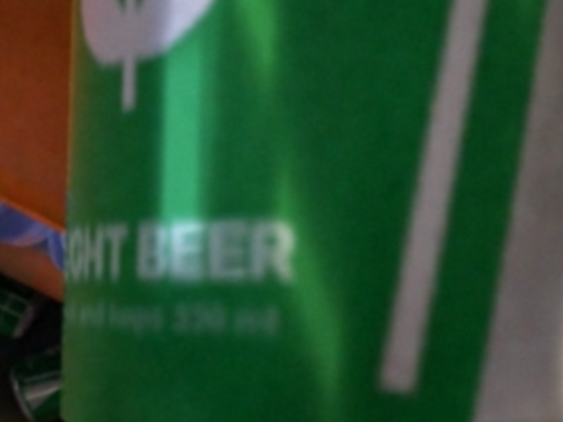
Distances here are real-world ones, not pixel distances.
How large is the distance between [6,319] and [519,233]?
94.9cm

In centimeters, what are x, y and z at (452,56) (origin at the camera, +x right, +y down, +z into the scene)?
(1.3, -1.2, 7.6)

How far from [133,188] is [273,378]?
0.020m

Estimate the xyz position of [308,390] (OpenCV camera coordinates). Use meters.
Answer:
(0.002, 0.013, 0.076)

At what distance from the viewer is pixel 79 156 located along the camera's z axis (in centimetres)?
9.4

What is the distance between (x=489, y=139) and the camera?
7.6 cm

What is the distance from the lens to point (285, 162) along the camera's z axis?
3.05 inches

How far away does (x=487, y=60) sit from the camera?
3.02 inches

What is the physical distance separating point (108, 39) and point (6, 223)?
0.694 m

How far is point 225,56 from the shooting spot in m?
0.080

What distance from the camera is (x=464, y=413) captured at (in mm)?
75

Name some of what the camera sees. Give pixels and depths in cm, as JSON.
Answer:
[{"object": "green can", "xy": [477, 179], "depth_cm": 7.6}]

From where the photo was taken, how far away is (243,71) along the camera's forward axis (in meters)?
0.079

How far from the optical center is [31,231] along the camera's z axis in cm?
80.7

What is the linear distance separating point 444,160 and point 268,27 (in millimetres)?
17
